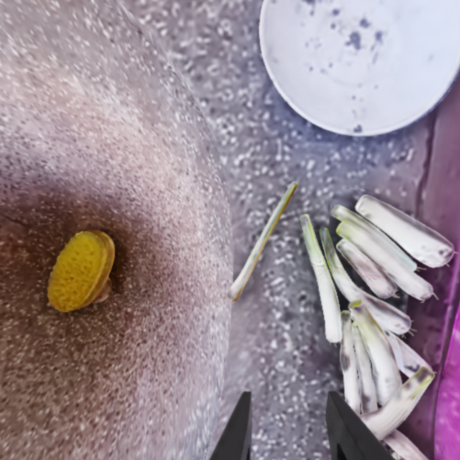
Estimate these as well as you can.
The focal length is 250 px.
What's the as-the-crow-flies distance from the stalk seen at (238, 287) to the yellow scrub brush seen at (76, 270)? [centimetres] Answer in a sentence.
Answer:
In the real scene, the stalk seen at (238, 287) and the yellow scrub brush seen at (76, 270) are separated by 31.8 cm, point to point.
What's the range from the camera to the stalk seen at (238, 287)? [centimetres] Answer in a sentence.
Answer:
Relative to the camera, the stalk seen at (238, 287) sits at a depth of 14.2 cm.
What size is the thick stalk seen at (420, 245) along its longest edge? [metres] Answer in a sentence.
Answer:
Tip to tip, the thick stalk seen at (420, 245) measures about 0.056 m.
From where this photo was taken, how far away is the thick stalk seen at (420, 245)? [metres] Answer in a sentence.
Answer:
Relative to the camera, the thick stalk seen at (420, 245) sits at a depth of 0.134 m.
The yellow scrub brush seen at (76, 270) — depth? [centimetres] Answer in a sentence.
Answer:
The yellow scrub brush seen at (76, 270) is at a depth of 34.6 cm.
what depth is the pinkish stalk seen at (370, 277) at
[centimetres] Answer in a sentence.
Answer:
The pinkish stalk seen at (370, 277) is at a depth of 13.9 cm.
